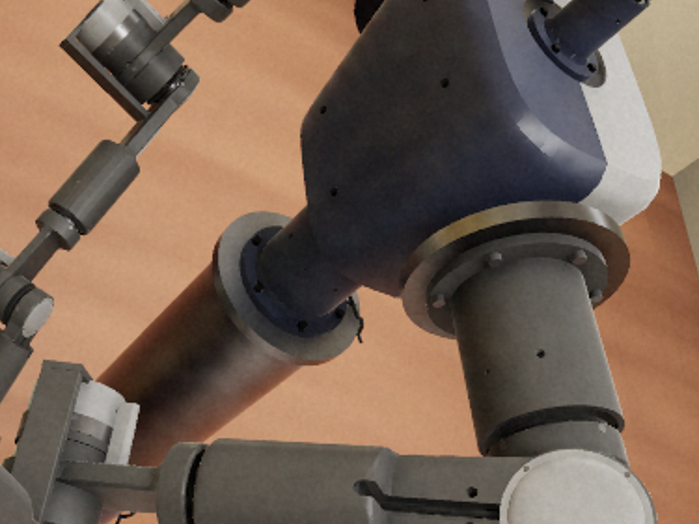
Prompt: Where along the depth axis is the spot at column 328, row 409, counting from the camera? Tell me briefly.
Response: I'd say 8.9ft.

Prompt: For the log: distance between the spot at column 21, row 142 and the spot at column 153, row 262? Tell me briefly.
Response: Roughly 1.6ft in a straight line.

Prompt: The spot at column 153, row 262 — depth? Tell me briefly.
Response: It's about 8.5ft away.

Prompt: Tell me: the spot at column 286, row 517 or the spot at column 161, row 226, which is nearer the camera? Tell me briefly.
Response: The spot at column 286, row 517 is closer.

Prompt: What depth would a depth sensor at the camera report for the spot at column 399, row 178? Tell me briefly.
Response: Approximately 2.6ft.

